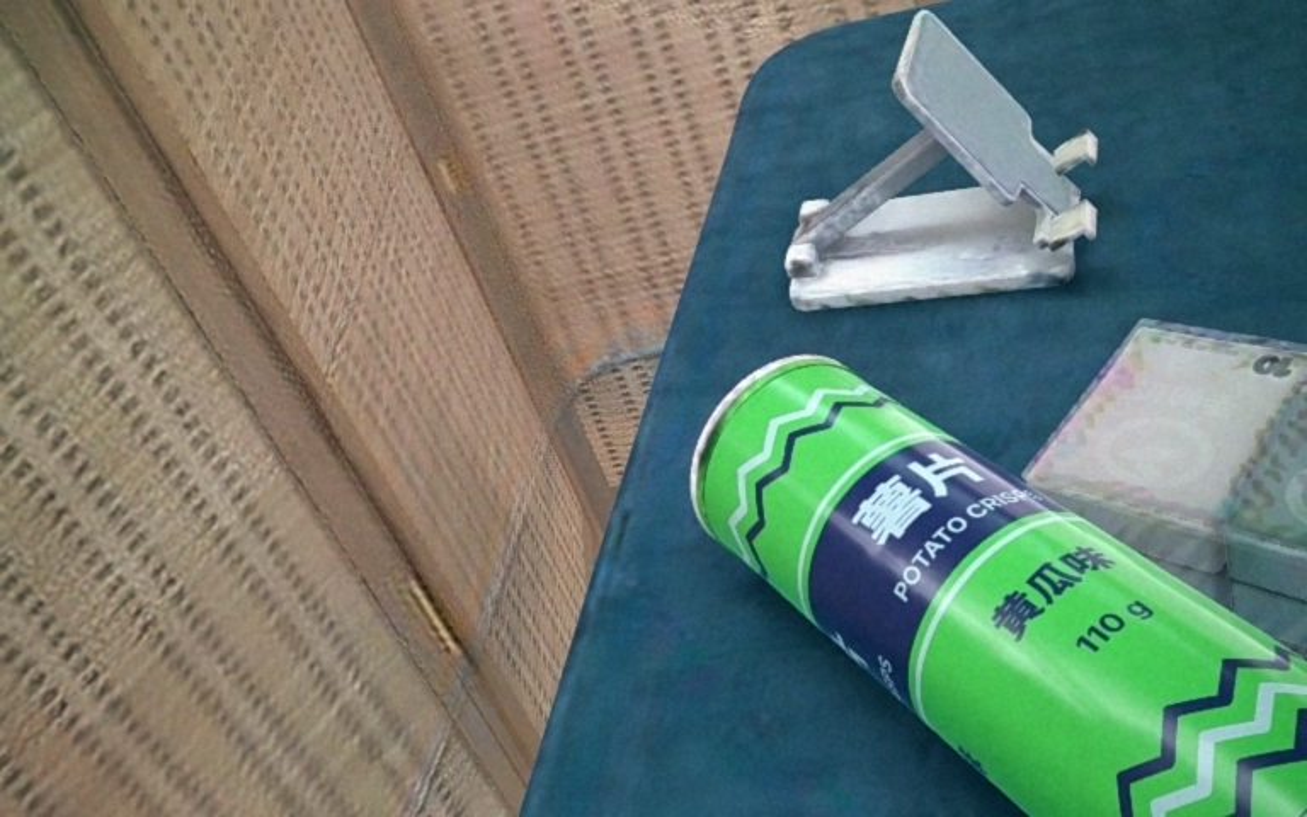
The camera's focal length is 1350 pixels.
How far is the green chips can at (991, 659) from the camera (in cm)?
33.1
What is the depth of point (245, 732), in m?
0.841
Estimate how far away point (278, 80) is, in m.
0.954
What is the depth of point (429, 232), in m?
1.235
